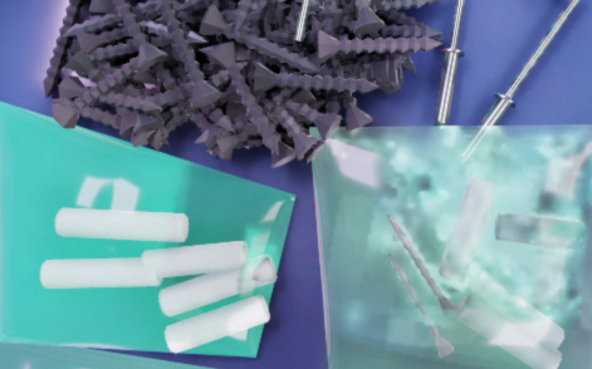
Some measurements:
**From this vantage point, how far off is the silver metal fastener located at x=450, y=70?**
156 millimetres

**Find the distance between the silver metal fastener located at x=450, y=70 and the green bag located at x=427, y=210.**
34 millimetres

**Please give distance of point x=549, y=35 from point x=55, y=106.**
114 millimetres

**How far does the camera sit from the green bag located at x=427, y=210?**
147 millimetres

